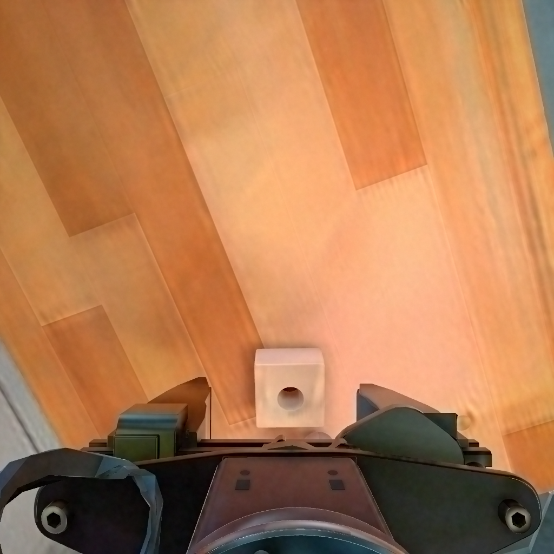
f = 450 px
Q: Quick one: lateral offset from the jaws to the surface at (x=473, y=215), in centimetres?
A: 7.9 cm to the right.
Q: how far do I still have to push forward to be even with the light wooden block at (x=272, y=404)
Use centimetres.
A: About 3.5 cm.
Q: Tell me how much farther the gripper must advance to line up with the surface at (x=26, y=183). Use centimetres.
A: About 2.5 cm.
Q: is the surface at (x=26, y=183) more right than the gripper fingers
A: No.
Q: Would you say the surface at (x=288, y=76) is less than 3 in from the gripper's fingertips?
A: No.
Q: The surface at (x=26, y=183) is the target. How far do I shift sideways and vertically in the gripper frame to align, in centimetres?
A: 10.5 cm to the left and 8.9 cm up.
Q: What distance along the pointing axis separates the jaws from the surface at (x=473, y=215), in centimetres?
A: About 2.8 cm.
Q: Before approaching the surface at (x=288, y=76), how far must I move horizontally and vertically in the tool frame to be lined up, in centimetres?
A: 0.2 cm to the right and 12.8 cm up.
